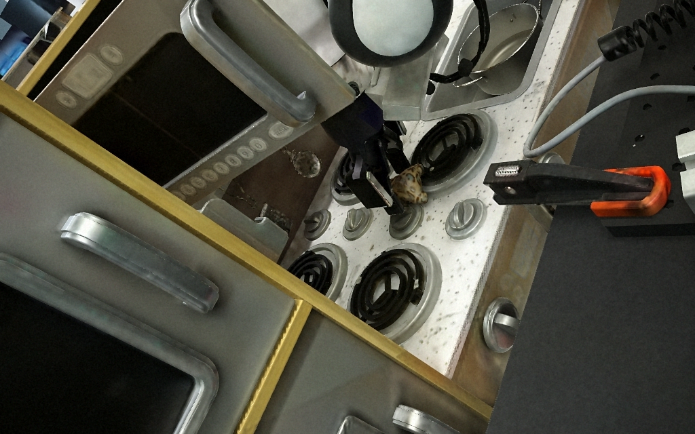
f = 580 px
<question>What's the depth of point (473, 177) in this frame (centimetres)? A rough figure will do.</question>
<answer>68</answer>
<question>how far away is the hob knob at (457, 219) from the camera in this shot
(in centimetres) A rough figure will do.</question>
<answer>63</answer>
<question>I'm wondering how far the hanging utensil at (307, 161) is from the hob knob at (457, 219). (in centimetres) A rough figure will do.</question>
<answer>30</answer>
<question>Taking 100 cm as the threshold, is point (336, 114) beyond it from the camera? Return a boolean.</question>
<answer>False</answer>
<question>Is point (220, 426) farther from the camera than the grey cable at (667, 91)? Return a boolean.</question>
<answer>True</answer>
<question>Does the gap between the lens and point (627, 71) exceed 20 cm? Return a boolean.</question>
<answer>True</answer>
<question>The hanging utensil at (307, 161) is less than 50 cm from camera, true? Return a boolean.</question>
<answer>False</answer>
